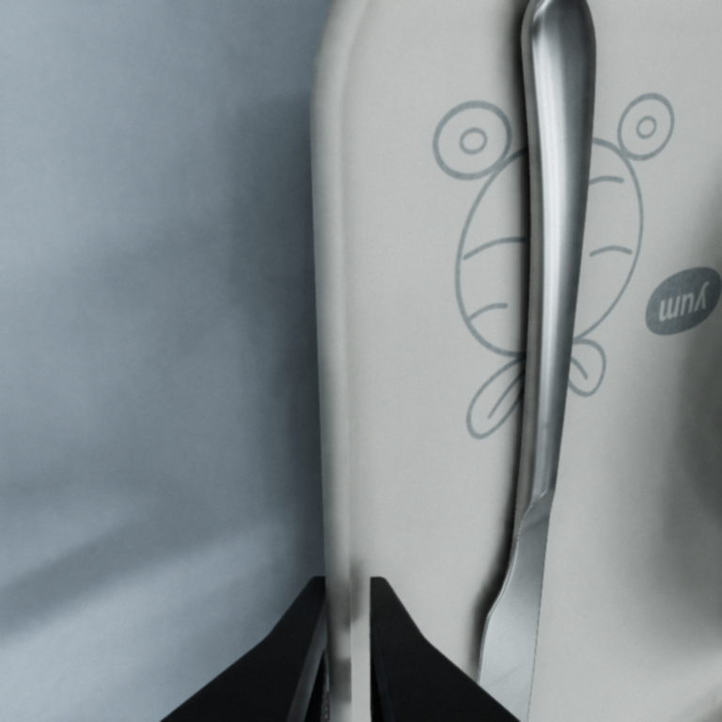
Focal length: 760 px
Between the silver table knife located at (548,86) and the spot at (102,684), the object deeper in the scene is the spot at (102,684).
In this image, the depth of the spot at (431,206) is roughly 14 cm.
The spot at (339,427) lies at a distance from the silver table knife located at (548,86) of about 7 cm.
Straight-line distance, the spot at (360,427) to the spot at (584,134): 7 cm.
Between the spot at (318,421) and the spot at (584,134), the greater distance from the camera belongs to the spot at (318,421).
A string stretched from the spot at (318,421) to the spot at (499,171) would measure 8 cm.
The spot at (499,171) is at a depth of 15 cm.
